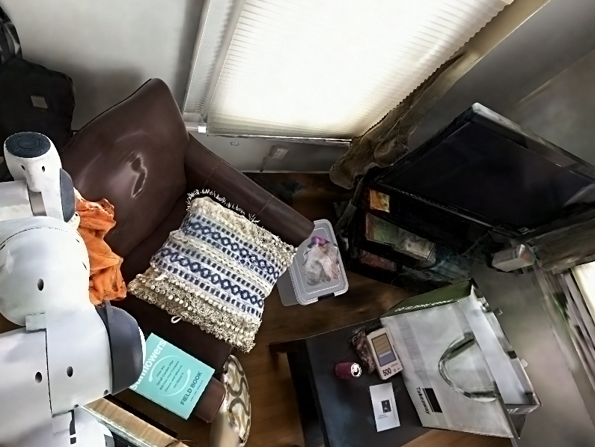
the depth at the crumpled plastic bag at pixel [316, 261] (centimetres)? 185 cm
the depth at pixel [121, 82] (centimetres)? 139 cm
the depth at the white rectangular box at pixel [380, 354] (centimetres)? 165 cm
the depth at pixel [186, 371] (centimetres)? 112 cm
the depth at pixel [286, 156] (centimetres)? 224 cm
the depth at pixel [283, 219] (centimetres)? 151 cm
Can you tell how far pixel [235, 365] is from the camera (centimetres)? 158 cm
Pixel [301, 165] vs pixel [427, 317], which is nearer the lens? pixel [427, 317]
